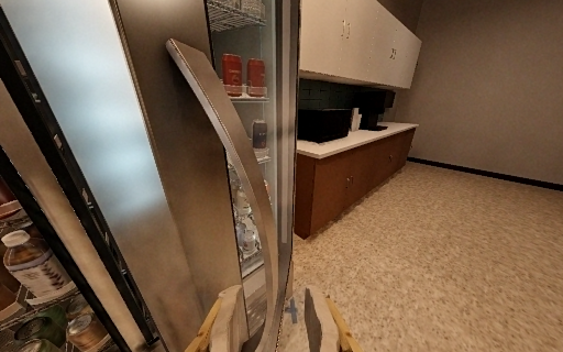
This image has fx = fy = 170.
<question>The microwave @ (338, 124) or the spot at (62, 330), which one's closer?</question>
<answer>spot at (62, 330)</answer>
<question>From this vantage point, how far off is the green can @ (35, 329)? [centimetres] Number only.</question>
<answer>48.4</answer>
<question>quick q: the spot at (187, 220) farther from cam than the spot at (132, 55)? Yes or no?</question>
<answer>yes</answer>
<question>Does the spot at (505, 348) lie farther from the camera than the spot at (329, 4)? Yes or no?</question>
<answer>no</answer>
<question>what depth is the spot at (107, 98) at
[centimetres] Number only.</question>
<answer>7.0</answer>
